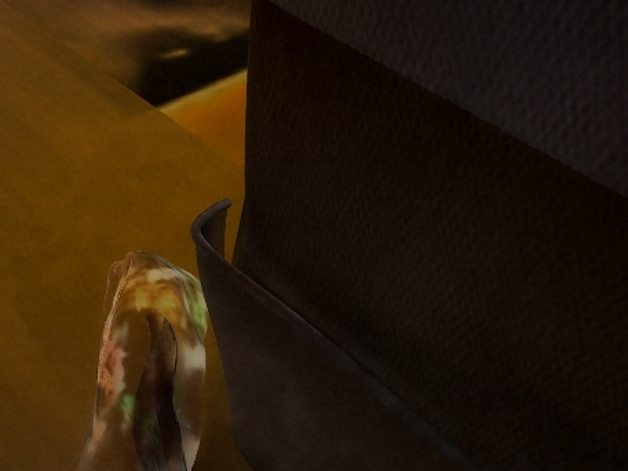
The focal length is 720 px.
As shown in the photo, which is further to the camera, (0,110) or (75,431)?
(0,110)

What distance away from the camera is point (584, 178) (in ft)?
0.541

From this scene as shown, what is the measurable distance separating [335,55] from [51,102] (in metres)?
0.590

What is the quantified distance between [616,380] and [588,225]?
4.7 cm

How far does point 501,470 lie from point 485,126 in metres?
0.133

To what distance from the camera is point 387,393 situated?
26.0 centimetres

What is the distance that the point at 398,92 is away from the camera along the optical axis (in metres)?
0.192

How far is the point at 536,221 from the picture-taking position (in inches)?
7.12

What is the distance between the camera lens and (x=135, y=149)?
2.237 ft

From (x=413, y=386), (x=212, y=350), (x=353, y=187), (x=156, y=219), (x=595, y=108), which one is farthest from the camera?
(x=156, y=219)

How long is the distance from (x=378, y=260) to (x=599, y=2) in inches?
4.41

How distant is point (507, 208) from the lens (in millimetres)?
185

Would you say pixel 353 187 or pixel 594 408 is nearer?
pixel 594 408

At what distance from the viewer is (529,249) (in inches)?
7.37

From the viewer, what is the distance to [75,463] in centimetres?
42.2

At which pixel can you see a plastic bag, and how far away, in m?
(149, 379), 0.437 m

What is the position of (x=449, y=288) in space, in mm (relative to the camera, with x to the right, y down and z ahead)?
(41, 16, 217)

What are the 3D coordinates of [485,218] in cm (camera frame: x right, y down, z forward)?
(4.6, -0.5, 19.2)
